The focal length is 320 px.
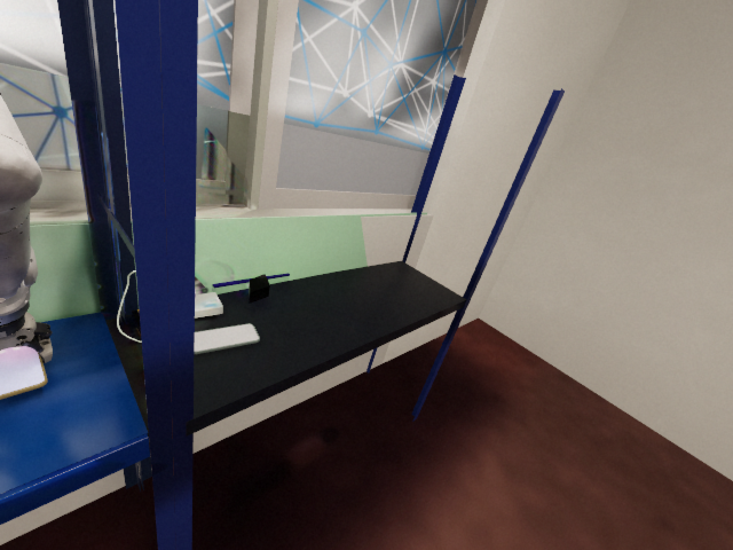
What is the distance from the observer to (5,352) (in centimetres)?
59.8

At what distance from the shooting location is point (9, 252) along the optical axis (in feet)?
1.198

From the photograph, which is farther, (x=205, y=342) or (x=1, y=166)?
(x=205, y=342)

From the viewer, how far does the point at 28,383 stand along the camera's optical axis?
1.825 feet

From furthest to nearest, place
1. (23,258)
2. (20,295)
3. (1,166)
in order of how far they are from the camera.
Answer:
(20,295)
(23,258)
(1,166)

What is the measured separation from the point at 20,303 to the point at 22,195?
346 mm

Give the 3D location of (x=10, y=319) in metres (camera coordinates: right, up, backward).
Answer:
(-0.551, -0.068, -0.496)

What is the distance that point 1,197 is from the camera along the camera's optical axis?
0.854ft

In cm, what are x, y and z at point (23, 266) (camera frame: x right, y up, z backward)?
(-42.8, 1.1, -39.9)

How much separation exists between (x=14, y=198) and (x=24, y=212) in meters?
0.092

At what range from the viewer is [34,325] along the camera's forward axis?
55.2 cm

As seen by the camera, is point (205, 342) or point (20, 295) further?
point (205, 342)

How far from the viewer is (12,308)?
485mm

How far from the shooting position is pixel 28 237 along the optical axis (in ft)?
1.245

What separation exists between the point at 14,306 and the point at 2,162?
392 mm

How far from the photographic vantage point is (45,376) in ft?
1.885

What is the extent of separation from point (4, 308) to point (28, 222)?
0.221 meters

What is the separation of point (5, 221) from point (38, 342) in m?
0.387

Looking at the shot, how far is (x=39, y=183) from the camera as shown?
27.4cm

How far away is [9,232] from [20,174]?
0.481ft

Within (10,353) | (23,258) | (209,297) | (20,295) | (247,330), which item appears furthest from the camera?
(209,297)

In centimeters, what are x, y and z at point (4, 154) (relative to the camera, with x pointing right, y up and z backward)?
(-26.7, 8.9, -23.5)

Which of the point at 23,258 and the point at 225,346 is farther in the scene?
the point at 225,346
